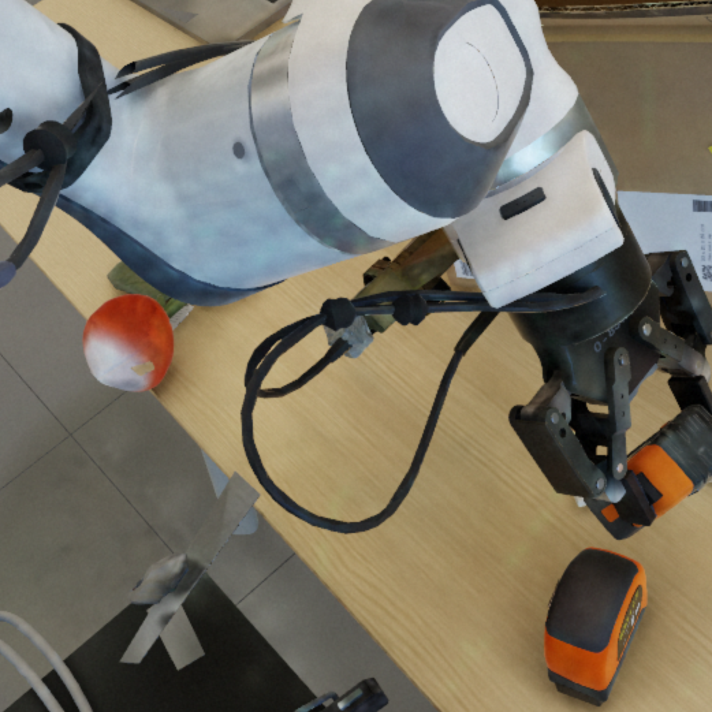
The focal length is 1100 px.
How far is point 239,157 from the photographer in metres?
0.418

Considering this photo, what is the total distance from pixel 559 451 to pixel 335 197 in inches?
7.73

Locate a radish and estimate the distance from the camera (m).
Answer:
(120, 357), 0.889 m

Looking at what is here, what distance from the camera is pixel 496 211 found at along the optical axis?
480 millimetres

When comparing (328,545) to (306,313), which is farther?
(306,313)

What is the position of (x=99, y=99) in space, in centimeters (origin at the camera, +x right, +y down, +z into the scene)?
(-9.7, -9.8, 42.5)

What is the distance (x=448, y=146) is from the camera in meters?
0.394

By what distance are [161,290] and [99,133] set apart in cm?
8.2

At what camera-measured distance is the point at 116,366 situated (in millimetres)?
891

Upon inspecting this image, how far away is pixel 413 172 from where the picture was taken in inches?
15.42

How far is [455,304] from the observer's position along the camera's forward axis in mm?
487

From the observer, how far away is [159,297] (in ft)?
3.192

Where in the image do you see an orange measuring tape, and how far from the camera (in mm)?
(591, 636), 617 mm

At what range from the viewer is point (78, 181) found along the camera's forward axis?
43.1 cm

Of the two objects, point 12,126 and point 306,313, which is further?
point 306,313

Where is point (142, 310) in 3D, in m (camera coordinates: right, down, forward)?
(-0.170, -0.036, 0.894)

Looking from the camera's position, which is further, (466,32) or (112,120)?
(112,120)

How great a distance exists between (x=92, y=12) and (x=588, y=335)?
101.0cm

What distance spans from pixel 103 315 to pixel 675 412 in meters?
0.453
